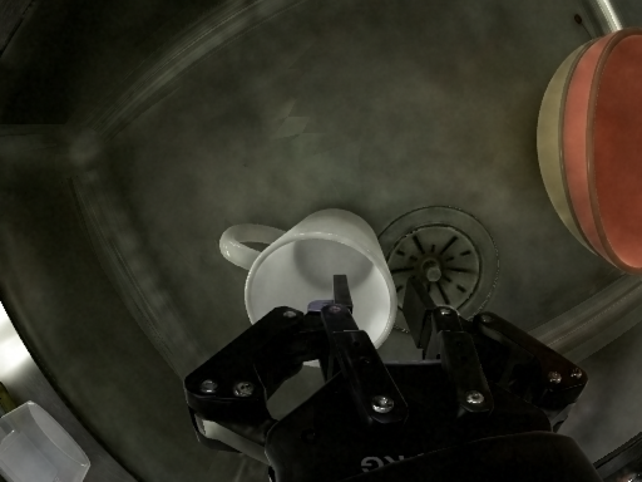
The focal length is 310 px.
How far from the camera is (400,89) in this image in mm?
200

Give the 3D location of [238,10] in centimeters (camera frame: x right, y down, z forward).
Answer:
(-6.2, -17.5, 18.4)

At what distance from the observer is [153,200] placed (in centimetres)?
24.9

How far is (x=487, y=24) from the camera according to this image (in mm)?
173

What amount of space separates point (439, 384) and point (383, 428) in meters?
0.029

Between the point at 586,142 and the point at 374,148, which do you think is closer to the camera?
the point at 586,142

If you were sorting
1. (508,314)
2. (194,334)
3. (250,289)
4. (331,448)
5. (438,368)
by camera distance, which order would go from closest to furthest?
(331,448), (438,368), (250,289), (508,314), (194,334)

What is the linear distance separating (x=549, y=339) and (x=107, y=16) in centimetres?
43.0

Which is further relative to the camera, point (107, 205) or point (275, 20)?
point (107, 205)

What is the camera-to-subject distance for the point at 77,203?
8.85 inches

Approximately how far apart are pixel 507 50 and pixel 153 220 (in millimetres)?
332

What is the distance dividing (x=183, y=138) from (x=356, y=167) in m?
0.144

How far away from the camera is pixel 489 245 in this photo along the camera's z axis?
227 millimetres

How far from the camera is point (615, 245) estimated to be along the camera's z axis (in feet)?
0.474

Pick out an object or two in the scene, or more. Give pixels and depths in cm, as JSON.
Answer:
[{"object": "beige bowl", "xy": [558, 92], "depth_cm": 12.2}]

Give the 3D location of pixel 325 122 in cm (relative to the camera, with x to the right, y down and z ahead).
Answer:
(0.3, -8.7, 21.5)

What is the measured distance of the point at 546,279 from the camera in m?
0.223

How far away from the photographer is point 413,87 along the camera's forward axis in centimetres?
19.9
